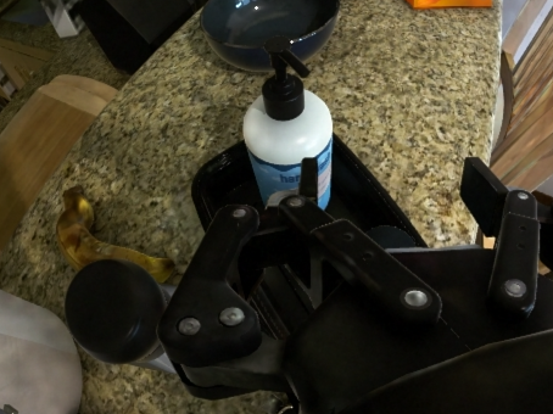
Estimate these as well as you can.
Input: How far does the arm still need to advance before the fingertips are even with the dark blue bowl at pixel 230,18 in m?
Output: 0.374
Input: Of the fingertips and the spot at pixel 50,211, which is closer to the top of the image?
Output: the fingertips
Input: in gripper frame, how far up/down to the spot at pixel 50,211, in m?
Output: 0.121 down
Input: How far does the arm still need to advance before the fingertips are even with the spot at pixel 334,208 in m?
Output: 0.140
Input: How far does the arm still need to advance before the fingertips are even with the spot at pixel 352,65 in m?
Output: 0.318
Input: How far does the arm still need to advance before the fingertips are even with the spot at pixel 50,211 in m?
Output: 0.129
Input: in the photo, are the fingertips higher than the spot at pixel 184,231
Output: yep
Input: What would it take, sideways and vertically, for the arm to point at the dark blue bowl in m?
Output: 0.167 to the left; 0.061 up
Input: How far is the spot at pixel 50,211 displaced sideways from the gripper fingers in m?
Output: 0.357 to the left
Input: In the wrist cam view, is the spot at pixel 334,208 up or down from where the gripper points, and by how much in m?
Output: 0.112 down
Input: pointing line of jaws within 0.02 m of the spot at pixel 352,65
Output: yep
